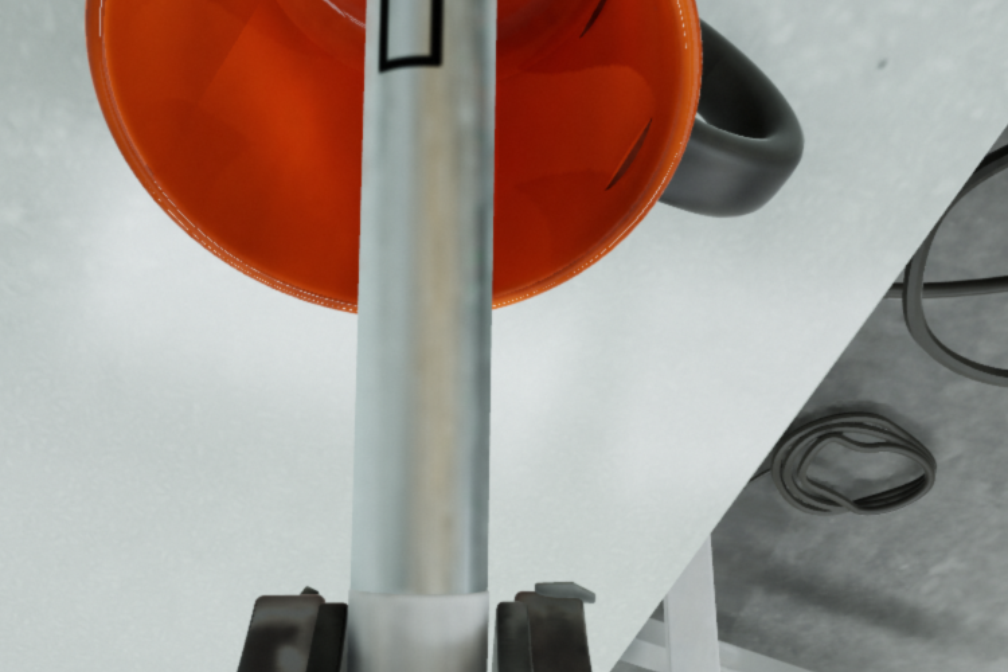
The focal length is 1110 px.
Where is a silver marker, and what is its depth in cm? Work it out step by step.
Location: (421, 198)
Edge pixels: (356, 366), (490, 369)
Apparent size = √((490 - 356)² + (369 - 366)²) = 134 px
Actual size ≈ 1.0 cm
Depth = focal length × actual size / apparent size = 1110 × 1.0 / 134 = 8.3 cm
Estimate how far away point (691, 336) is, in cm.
29.8
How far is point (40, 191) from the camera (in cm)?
27.8
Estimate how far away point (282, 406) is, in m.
0.325
